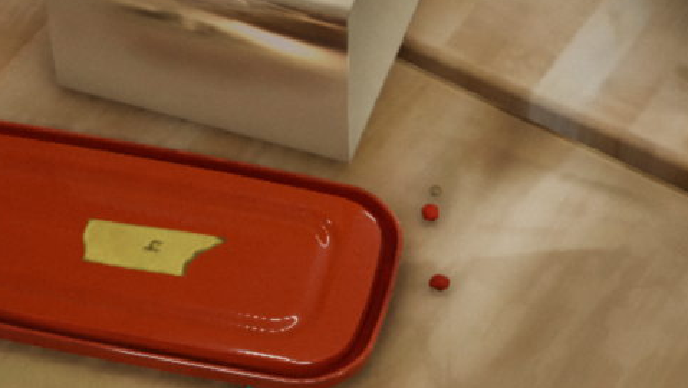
How much is the distance from the red plastic container lid @ (230,293) to the spot at pixel (141,76)? Reply in plain English. The vector from the red plastic container lid @ (230,293) to the spot at pixel (141,76) has a length of 0.13 m.
Depth to the spot at pixel (260,247), please. Reply in plain English. By my estimate, the spot at pixel (260,247) is 1.22 m from the camera.
Report the depth value at the red plastic container lid @ (230,293). Reply in plain English. The red plastic container lid @ (230,293) lies at roughly 1.21 m from the camera.
Report the point-to-point distance between the spot at pixel (516,269) and the spot at pixel (269,59). Reply in plain English. The 3D distance between the spot at pixel (516,269) and the spot at pixel (269,59) comes to 0.15 m.
So how far away from us is the spot at pixel (141,76) in this picture? Reply in plain English. The camera depth at the spot at pixel (141,76) is 1.28 m.
